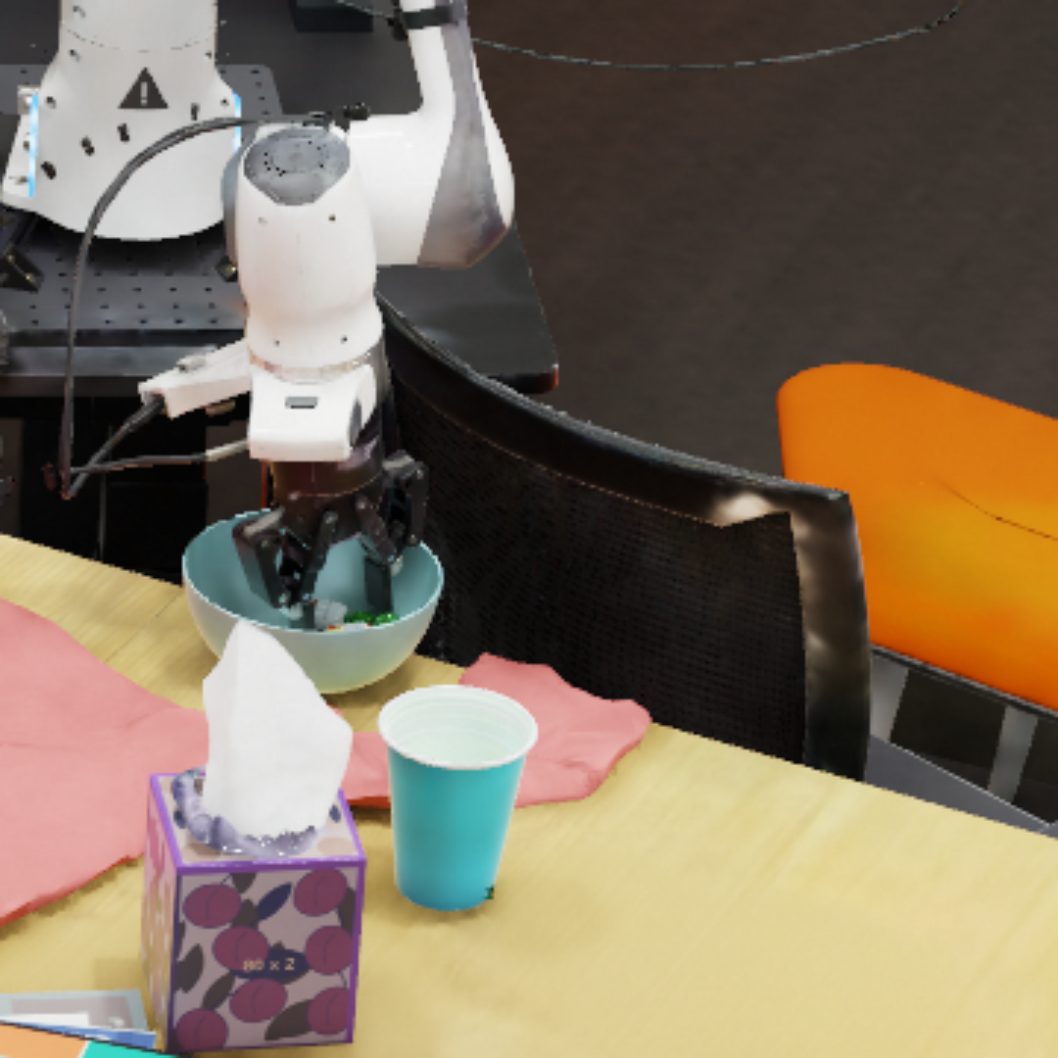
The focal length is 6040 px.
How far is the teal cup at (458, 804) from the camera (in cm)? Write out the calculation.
Actual size ~ 13.8 cm
Opposite edges: (458, 685), (458, 910)
Size in pixels = 910 - 685 = 225 px
Distance from the camera = focal length * actual size / size in pixels = 6040 * 13.8 / 225 = 370.5 cm
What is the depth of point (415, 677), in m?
3.960
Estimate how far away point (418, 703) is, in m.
3.711
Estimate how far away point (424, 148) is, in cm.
385.9
